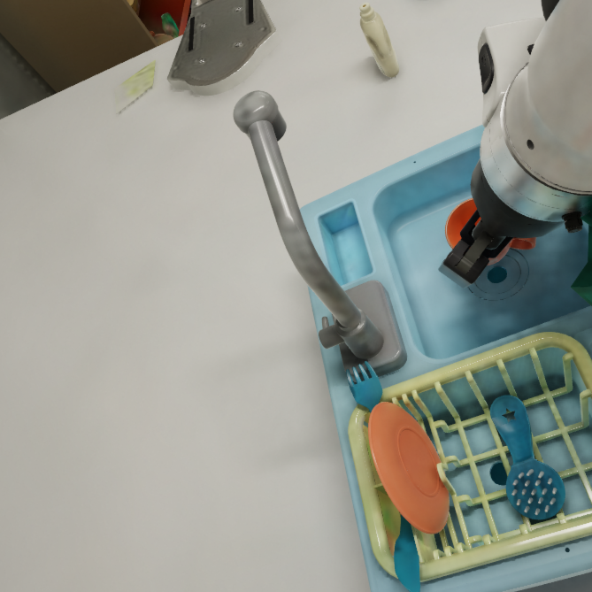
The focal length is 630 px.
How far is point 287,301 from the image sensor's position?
72.5 centimetres

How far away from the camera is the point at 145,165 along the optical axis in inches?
38.49

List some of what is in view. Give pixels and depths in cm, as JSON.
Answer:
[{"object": "grey toy faucet", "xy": [355, 334], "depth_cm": 48.0}, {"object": "orange plate", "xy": [400, 440], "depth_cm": 45.3}, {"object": "yellow dish drying rack", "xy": [561, 526], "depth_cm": 39.7}]

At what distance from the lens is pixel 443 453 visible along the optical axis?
1.631 feet

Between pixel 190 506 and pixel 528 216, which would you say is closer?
pixel 528 216

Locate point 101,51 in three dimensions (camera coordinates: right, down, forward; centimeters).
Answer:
(-46.6, -58.6, 153.0)

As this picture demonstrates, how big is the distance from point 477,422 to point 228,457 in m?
0.27

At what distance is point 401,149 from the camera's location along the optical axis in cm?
76.7

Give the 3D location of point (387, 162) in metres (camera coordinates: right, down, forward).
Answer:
(0.111, -0.162, 0.766)

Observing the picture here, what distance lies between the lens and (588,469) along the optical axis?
0.46 m

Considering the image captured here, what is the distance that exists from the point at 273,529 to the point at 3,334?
0.53 meters

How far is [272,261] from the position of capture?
76.6 centimetres

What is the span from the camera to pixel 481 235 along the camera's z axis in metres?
0.46

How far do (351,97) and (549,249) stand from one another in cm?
39.3

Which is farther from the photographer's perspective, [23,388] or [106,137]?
[106,137]

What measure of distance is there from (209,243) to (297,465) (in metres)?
0.34

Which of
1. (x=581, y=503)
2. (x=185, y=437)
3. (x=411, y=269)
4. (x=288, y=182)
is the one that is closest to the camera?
(x=288, y=182)

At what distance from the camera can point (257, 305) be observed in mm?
741
